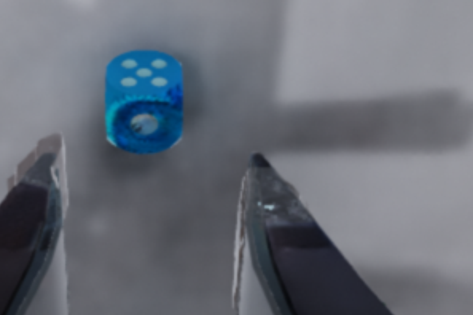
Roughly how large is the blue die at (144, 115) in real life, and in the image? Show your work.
True size ≈ 1.7 cm
Opposite edges: (144, 50), (144, 154)
Size in pixels = 154 - 50 = 104 px
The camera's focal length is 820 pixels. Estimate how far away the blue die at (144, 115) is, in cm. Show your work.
Depth = focal length * true size / size in pixels = 820 * 1.7 / 104 = 13.4 cm
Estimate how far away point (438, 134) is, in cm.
14.9
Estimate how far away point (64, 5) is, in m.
0.130
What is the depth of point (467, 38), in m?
0.136
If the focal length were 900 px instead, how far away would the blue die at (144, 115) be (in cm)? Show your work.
Depth = focal length * true size / size in pixels = 900 * 1.7 / 104 = 14.7 cm
